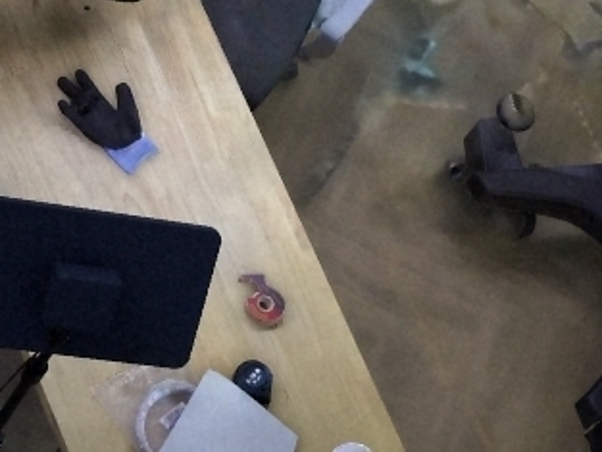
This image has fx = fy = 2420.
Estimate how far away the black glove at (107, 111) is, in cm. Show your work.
Actual size ≈ 17.2 cm
Edge pixels: (77, 81), (151, 155)
Size in the image = sqrt((151 - 77)^2 + (155 - 81)^2) = 105 px
Depth = focal length * actual size / size in the image = 2420 * 17.2 / 105 = 396.4 cm
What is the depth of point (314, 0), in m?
4.520
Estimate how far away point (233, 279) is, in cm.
388.9
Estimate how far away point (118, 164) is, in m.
3.900
